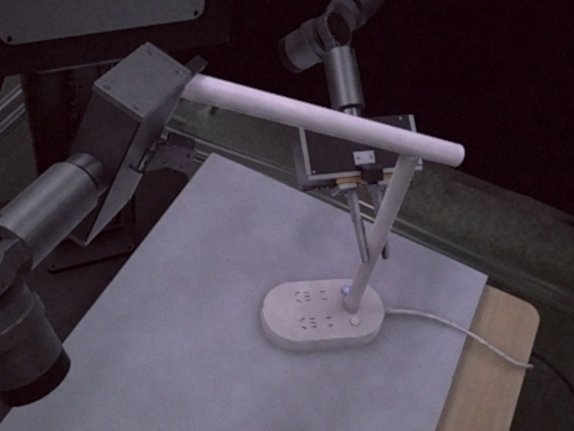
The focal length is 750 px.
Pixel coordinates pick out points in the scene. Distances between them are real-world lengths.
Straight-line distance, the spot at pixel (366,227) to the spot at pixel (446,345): 0.2 metres.
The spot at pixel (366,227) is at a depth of 1.2 metres.
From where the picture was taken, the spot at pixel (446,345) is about 1.1 metres away.
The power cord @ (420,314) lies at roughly 1.1 metres from the camera.
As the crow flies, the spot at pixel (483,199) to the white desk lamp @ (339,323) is 1.2 metres.
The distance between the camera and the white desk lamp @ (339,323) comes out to 1.1 metres.
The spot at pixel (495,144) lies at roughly 1.7 metres from the camera.
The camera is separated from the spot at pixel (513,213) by 2.2 metres.
